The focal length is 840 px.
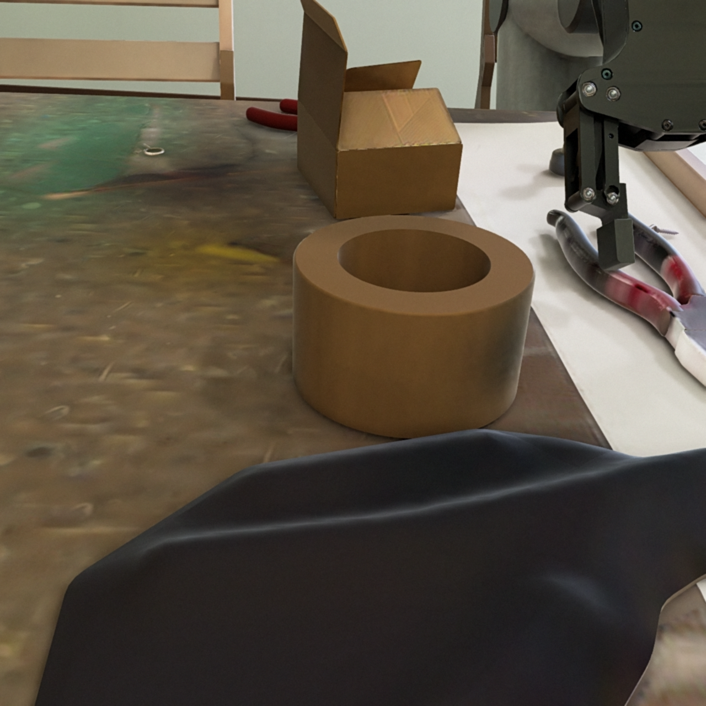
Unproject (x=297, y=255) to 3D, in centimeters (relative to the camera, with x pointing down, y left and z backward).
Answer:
(-3.4, 1.9, -29.5)

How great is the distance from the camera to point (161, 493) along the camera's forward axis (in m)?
0.26

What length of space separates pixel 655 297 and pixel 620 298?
18 mm

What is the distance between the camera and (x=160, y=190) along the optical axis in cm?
48.5

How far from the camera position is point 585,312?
371 millimetres

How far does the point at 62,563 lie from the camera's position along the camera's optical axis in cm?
23.0

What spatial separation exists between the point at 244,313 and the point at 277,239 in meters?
0.08

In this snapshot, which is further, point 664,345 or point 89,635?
point 664,345

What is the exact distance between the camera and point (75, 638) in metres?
0.20

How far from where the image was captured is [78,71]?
127.8cm

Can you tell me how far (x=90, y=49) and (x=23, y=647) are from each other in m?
1.24

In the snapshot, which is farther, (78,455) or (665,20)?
(665,20)

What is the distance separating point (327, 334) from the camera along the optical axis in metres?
0.28

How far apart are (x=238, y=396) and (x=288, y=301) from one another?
0.08m

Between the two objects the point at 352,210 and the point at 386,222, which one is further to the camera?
the point at 352,210

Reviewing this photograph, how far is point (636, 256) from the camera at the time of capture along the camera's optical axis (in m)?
0.43

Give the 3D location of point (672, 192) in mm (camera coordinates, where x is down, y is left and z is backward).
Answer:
(-98, -196, -515)
